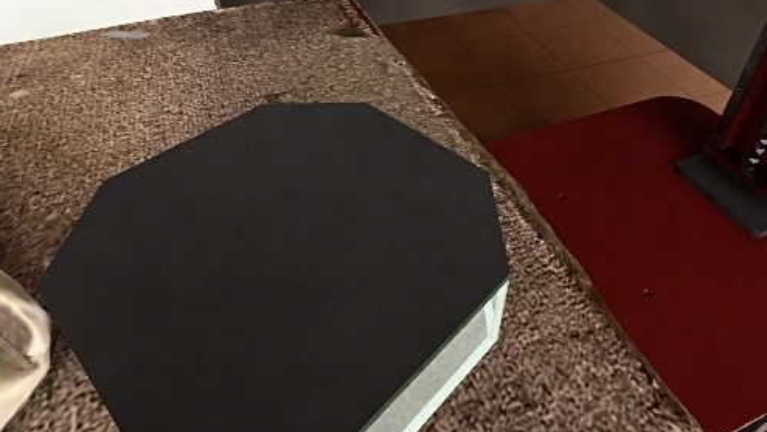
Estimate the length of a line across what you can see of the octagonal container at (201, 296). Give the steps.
Physical span ≈ 13.4 cm
Opposite edges: (107, 408), (492, 184)
Span in pixels = √((492 − 107)² + (408 − 184)²) = 445 px
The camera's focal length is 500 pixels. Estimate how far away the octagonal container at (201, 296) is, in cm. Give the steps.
Distance from the camera = focal length × physical span / span in pixels = 500 × 13.4 / 445 = 15.1 cm
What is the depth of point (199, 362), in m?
0.137
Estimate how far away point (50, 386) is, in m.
0.172
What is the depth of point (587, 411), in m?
0.167
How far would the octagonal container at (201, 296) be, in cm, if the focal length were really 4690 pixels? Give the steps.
Distance from the camera = focal length × physical span / span in pixels = 4690 × 13.4 / 445 = 141.2 cm
